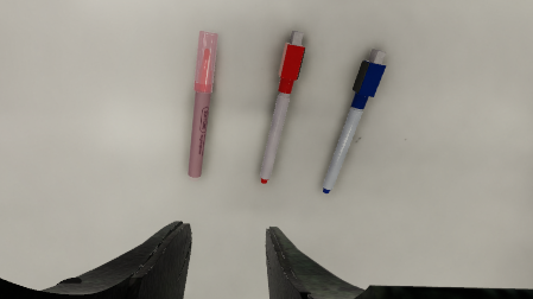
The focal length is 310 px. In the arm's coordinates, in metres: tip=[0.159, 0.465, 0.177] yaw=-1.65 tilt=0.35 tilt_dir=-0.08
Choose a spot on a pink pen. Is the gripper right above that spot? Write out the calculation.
Pink pen: at (198, 137)
Spot straight below the gripper: (230, 136)
Gap right in the image ≈ -0.024 m
Gap up in the image ≈ 0.003 m
Image right, in the arm's axes = (cos(yaw), sin(yaw)) = (cos(-1.65), sin(-1.65)) = (-0.079, -0.997)
Image up, in the arm's axes = (-sin(yaw), cos(yaw)) = (0.997, -0.079)
Move = gap right * image right + gap up * image up = -0.024 * (-0.079, -0.997) + 0.003 * (0.997, -0.079) = (0.005, 0.024) m
Target = tip + move = (0.159, 0.465) + (0.005, 0.024) = (0.164, 0.489) m
Distance to move = sqrt(0.005^2 + 0.024^2) = 0.025 m
Lined up (within 0.02 m)? 0.025 >= 0.02, so no
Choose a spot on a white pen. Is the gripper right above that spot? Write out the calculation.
White pen: at (285, 100)
Spot straight below the gripper: (230, 136)
Gap right in the image ≈ 0.041 m
Gap up in the image ≈ 0.031 m
Image right, in the arm's axes = (cos(yaw), sin(yaw)) = (cos(-1.65), sin(-1.65)) = (-0.079, -0.997)
Image up, in the arm's axes = (-sin(yaw), cos(yaw)) = (0.997, -0.079)
Move = gap right * image right + gap up * image up = 0.041 * (-0.079, -0.997) + 0.031 * (0.997, -0.079) = (0.028, -0.043) m
Target = tip + move = (0.159, 0.465) + (0.028, -0.043) = (0.187, 0.422) m
Distance to move = sqrt(0.028^2 + (-0.043)^2) = 0.051 m
Lined up (within 0.02 m)? 0.051 >= 0.02, so no
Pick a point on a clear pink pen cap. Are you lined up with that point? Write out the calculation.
Clear pink pen cap: at (205, 62)
Spot straight below the gripper: (230, 136)
Gap right in the image ≈ -0.017 m
Gap up in the image ≈ 0.057 m
Image right, in the arm's axes = (cos(yaw), sin(yaw)) = (cos(-1.65), sin(-1.65)) = (-0.079, -0.997)
Image up, in the arm's axes = (-sin(yaw), cos(yaw)) = (0.997, -0.079)
Move = gap right * image right + gap up * image up = -0.017 * (-0.079, -0.997) + 0.057 * (0.997, -0.079) = (0.058, 0.012) m
Target = tip + move = (0.159, 0.465) + (0.058, 0.012) = (0.217, 0.477) m
Distance to move = sqrt(0.058^2 + 0.012^2) = 0.059 m
Lined up (within 0.02 m)? 0.059 >= 0.02, so no
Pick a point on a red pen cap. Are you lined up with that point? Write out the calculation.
Red pen cap: at (285, 74)
Spot straight below the gripper: (230, 136)
Gap right in the image ≈ 0.038 m
Gap up in the image ≈ 0.050 m
Image right, in the arm's axes = (cos(yaw), sin(yaw)) = (cos(-1.65), sin(-1.65)) = (-0.079, -0.997)
Image up, in the arm's axes = (-sin(yaw), cos(yaw)) = (0.997, -0.079)
Move = gap right * image right + gap up * image up = 0.038 * (-0.079, -0.997) + 0.050 * (0.997, -0.079) = (0.047, -0.042) m
Target = tip + move = (0.159, 0.465) + (0.047, -0.042) = (0.206, 0.423) m
Distance to move = sqrt(0.047^2 + (-0.042)^2) = 0.063 m
Lined up (within 0.02 m)? 0.063 >= 0.02, so no
